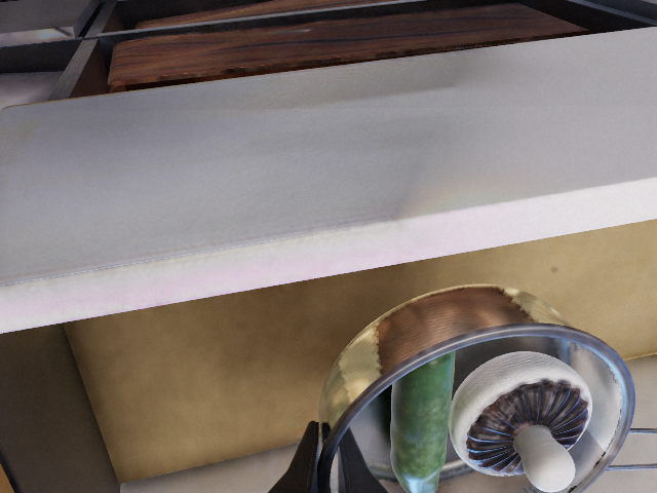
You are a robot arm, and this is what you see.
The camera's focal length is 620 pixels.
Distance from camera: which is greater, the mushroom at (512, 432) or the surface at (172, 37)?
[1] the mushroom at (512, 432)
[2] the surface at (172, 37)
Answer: [2]
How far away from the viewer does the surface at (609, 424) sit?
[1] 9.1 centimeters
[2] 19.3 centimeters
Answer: [2]
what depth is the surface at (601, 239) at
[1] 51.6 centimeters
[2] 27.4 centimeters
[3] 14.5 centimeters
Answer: [2]
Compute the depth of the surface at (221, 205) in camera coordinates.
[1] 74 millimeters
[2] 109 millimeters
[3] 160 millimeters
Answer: [3]
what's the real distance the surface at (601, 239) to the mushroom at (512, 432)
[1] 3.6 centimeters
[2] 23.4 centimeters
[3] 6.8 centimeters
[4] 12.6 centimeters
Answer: [4]
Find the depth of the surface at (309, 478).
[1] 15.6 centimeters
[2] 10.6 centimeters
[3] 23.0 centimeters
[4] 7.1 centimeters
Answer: [1]
